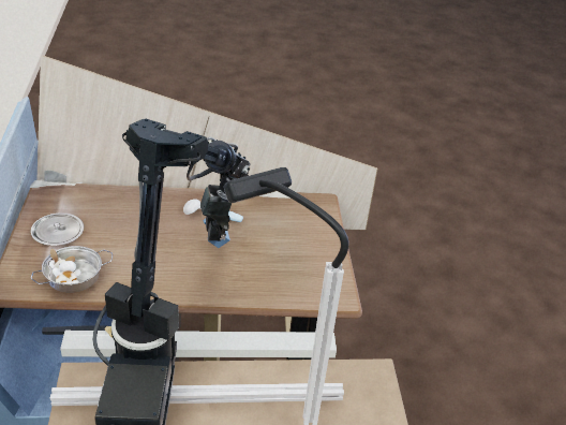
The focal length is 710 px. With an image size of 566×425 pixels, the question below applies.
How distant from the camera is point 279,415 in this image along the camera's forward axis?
109.4cm

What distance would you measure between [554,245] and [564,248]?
3.5cm

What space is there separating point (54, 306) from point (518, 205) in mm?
2012

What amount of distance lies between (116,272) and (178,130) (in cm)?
32.1

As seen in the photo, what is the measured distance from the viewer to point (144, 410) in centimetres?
98.5

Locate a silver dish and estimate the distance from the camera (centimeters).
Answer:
(88,255), 131.8 centimeters

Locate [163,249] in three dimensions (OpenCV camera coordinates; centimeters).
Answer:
(-23.1, 7.2, 137.0)

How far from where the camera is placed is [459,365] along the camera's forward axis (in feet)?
6.817

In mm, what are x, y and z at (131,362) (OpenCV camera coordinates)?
(-226, 223, 1054)

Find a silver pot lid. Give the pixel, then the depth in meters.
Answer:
(61, 232), 1.379 meters

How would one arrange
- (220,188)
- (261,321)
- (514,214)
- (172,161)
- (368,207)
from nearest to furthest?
(172,161), (220,188), (368,207), (261,321), (514,214)

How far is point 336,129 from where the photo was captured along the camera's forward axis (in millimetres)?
3088

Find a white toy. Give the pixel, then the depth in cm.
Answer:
[63,275], 125.2 cm

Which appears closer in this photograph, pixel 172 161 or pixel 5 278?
pixel 172 161

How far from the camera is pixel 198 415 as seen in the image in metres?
1.084

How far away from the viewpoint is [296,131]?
10.002 ft

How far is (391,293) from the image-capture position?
2300 millimetres

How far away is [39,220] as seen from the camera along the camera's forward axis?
140.2 centimetres

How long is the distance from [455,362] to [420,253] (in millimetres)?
488

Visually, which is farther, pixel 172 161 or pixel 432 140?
pixel 432 140
